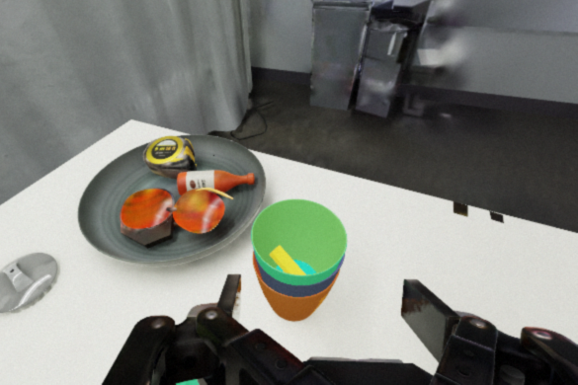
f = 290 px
Before approaching the tape measure, how far must I move horizontally and vertically to be lined up, in centimeters?

left 17.4, then up 6.0

Horizontal and vertical move so the jaws point at the blue cup located at (x=318, y=288), in centimeters?

right 1.2, then down 3.3

What about the small grey lid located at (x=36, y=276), within 60 centimeters of the jaw tips?

yes

you're the gripper. is the red safety glasses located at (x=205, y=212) less than 10 centimeters from your fingertips?

no

Tell me the gap between the fingertips and the yellow block. (in centimeters)

10.9

In image terms, is pixel (x=431, y=219) left of the end effector?

no

